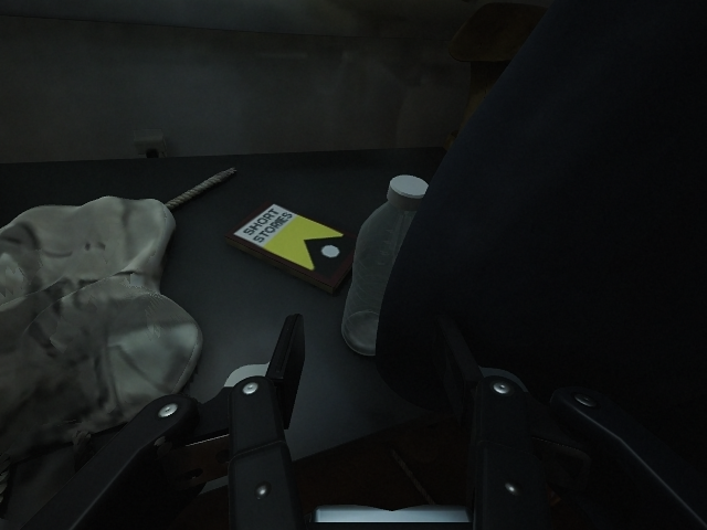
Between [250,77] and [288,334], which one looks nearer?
[288,334]

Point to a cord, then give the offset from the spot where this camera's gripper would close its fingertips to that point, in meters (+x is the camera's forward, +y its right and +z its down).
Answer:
(170, 203), offset (0.335, -0.281, -0.120)

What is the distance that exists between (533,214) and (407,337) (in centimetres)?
9.2

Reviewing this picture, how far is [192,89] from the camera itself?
0.837 meters

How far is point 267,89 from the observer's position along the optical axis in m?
0.913

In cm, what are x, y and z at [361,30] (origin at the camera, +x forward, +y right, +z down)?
(85.0, 2.3, -64.1)

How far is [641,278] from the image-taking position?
84 mm

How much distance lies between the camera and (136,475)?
0.214 ft

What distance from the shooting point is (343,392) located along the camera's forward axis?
31.2cm

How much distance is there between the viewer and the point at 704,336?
8.8cm

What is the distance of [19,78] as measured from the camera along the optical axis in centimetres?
69.1

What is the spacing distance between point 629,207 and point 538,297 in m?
0.037

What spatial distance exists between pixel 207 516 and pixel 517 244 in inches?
29.42

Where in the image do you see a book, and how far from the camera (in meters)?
(275, 229), 0.453 meters

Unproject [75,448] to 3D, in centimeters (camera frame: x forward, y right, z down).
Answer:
(24.6, -21.9, 14.5)

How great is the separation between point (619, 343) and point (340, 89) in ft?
3.542

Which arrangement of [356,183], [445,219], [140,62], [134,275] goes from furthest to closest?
1. [140,62]
2. [356,183]
3. [134,275]
4. [445,219]

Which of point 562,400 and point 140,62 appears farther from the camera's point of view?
point 140,62

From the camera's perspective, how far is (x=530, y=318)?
0.347ft
